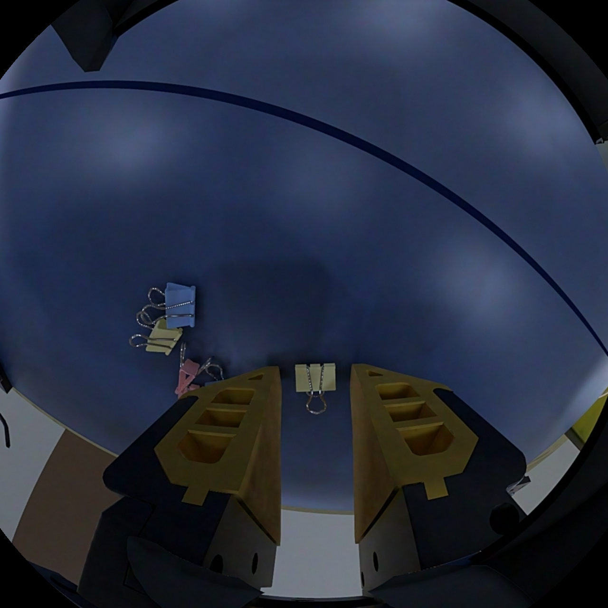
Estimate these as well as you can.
the yellow binder clip at (304, 376) camera depth: 0.09 metres.
the pink binder clip at (191, 367) distance to camera: 0.09 metres.
the spot at (123, 331) depth: 0.09 metres.
the blue binder clip at (177, 313) depth from viewpoint: 0.08 metres.
depth of the spot at (49, 227): 0.07 metres.
